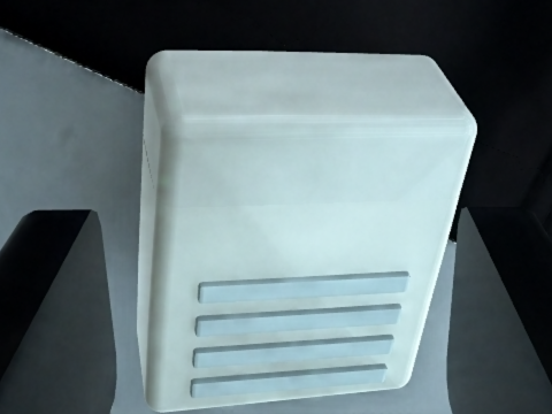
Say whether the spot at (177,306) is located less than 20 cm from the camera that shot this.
Yes
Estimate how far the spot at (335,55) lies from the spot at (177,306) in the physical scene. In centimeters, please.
4.0 cm
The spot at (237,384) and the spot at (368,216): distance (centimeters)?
3.2 cm
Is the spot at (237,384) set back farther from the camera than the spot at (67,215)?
Yes
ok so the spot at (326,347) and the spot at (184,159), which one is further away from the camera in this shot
The spot at (326,347)
